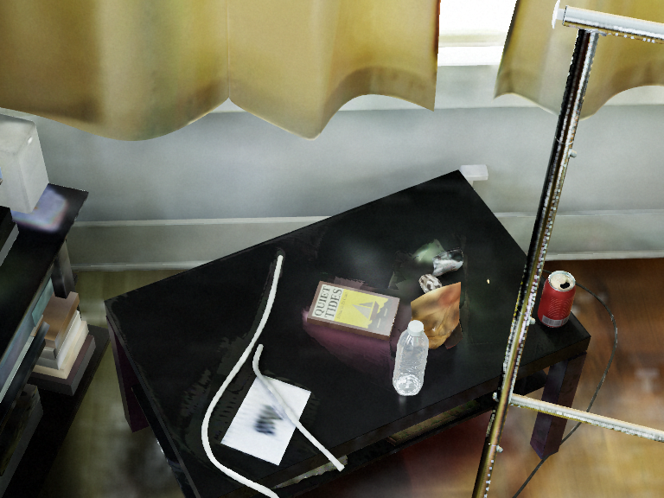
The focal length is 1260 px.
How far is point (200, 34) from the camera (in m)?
2.523
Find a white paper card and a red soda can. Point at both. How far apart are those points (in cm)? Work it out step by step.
White paper card: pixel (269, 424), depth ~ 248.9 cm
Red soda can: pixel (564, 294), depth ~ 260.2 cm
Offset in the image plane ~ 65.7 cm
Depth offset = 260.2 - 248.9 = 11.3 cm
Straight-line distance = sqrt(offset in the image plane**2 + depth offset**2) = sqrt(65.7**2 + 11.3**2) = 66.7 cm
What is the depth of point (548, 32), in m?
2.619
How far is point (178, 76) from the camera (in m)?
2.565
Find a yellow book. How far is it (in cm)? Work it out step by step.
Pixel: (331, 297)
Edge pixels: (313, 301), (395, 319)
Apparent size = sqrt((395 - 313)**2 + (319 - 301)**2) = 84 px
True size ~ 17.9 cm
Depth = focal length * true size / apparent size = 1260 * 17.9 / 84 = 268.5 cm
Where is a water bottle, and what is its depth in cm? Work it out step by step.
Pixel: (407, 368)
Edge pixels: (395, 361), (425, 365)
Apparent size = sqrt((425 - 395)**2 + (365 - 361)**2) = 30 px
True size ~ 6.1 cm
Depth = focal length * true size / apparent size = 1260 * 6.1 / 30 = 256.2 cm
